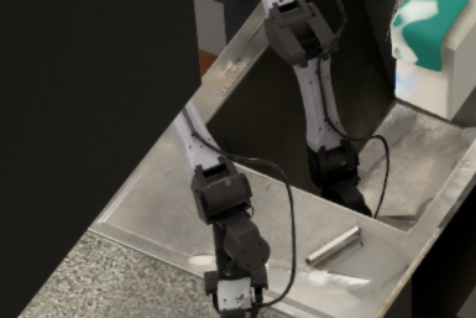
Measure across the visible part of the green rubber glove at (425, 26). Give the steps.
Physical size ≈ 8.8 cm
Endpoints: (394, 14), (445, 34)
Apparent size = √((445 - 394)² + (34 - 14)²) = 55 px
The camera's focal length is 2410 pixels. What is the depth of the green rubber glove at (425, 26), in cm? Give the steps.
Distance = focal length · physical size / apparent size = 2410 · 8.8 / 55 = 385.6 cm
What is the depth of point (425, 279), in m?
4.231
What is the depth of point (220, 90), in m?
4.333
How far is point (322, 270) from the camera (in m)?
4.048
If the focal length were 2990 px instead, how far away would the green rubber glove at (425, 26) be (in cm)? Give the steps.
Distance = focal length · physical size / apparent size = 2990 · 8.8 / 55 = 478.4 cm
